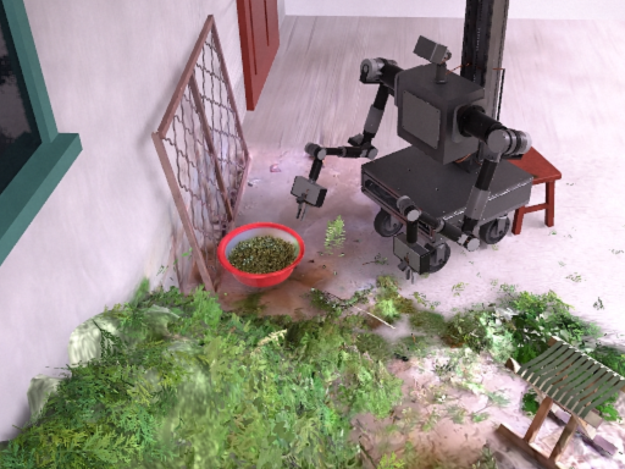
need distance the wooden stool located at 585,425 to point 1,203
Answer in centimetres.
~185 centimeters.
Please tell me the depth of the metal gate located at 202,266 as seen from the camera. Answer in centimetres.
~311 centimeters.
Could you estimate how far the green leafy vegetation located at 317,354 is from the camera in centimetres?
~289 centimeters.
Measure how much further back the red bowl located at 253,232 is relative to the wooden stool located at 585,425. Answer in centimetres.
~103 centimeters.
